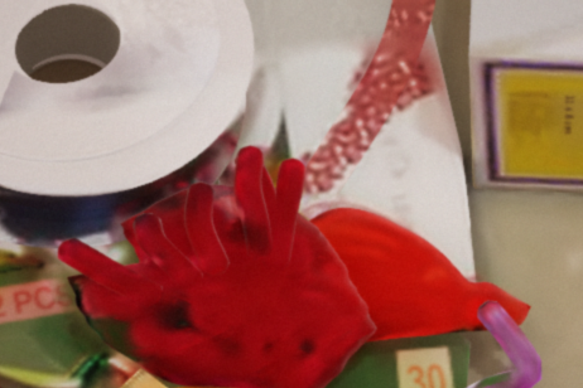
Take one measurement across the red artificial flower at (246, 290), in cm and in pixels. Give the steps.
Actual span ≈ 6.9 cm
Edge pixels: (123, 355), (331, 246)
Apparent span = sqrt((331 - 123)^2 + (355 - 246)^2) = 235 px
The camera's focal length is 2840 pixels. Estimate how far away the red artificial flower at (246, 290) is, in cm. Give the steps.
Depth = focal length * actual span / apparent span = 2840 * 6.9 / 235 = 83.4 cm
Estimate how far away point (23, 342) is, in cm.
86.0
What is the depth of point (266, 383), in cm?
81.1
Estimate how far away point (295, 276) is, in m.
0.825
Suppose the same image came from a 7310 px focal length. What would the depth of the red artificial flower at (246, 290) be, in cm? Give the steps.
Depth = focal length * actual span / apparent span = 7310 * 6.9 / 235 = 214.6 cm
